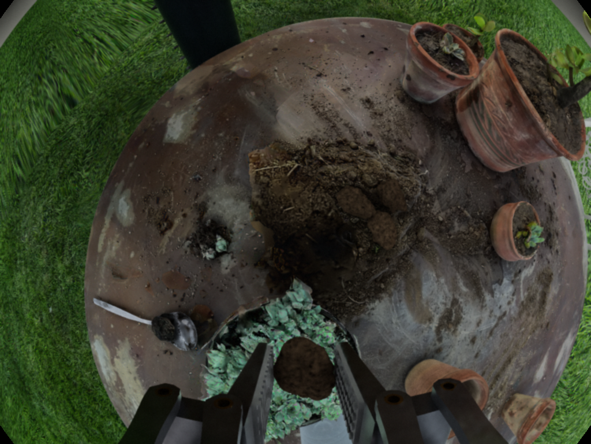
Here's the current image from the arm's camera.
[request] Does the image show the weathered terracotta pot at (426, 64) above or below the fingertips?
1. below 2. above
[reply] 2. above
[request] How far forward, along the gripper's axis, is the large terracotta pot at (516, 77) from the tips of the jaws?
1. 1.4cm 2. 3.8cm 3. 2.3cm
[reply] 2. 3.8cm
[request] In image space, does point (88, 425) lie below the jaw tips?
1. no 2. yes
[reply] 2. yes
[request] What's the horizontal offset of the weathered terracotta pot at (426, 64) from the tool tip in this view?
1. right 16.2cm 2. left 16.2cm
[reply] 1. right 16.2cm
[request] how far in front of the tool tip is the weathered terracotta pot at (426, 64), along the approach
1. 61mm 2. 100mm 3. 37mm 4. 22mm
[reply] 2. 100mm
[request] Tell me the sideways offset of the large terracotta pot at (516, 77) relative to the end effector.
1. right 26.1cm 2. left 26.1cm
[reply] 1. right 26.1cm
